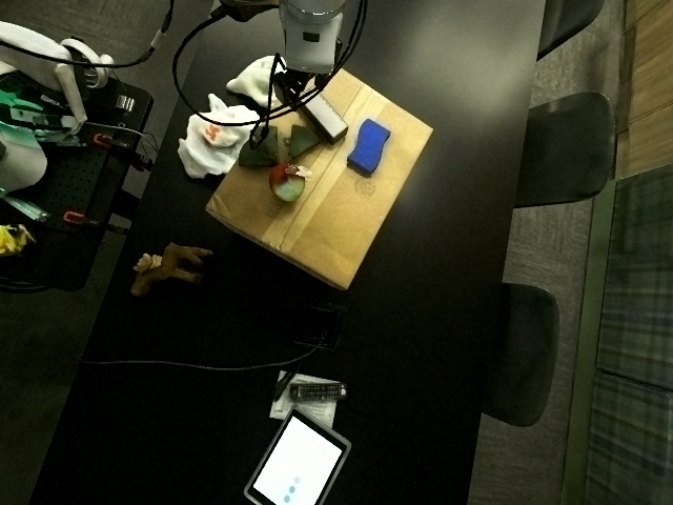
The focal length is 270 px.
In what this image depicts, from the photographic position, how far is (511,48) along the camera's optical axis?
1070 millimetres

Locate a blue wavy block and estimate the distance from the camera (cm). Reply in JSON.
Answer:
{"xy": [370, 134], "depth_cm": 61.8}

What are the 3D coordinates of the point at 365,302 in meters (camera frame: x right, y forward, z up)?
(0.094, 0.868, -0.163)

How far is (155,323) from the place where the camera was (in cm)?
76.4

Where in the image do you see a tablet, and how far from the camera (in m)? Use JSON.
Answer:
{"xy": [282, 480], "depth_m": 0.718}

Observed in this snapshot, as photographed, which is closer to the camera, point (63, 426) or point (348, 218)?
point (348, 218)

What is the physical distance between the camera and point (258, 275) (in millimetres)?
823

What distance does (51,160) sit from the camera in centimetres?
70.9

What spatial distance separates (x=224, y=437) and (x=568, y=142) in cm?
165.6

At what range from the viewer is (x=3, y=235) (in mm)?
640

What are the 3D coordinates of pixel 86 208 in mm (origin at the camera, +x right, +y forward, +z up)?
(-670, 712, 117)

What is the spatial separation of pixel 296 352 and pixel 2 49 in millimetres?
938

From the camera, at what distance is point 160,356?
758 mm

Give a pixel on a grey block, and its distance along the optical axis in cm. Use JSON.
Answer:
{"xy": [331, 133], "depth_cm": 59.6}

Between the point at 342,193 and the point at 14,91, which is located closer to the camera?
the point at 342,193

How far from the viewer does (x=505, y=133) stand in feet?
3.36

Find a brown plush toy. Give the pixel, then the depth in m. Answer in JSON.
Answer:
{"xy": [170, 257], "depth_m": 0.738}

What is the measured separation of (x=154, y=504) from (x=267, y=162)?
3.125 feet

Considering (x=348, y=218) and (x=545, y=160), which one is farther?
(x=545, y=160)

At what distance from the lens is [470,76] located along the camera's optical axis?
1.02 m

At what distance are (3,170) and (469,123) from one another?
1.35m
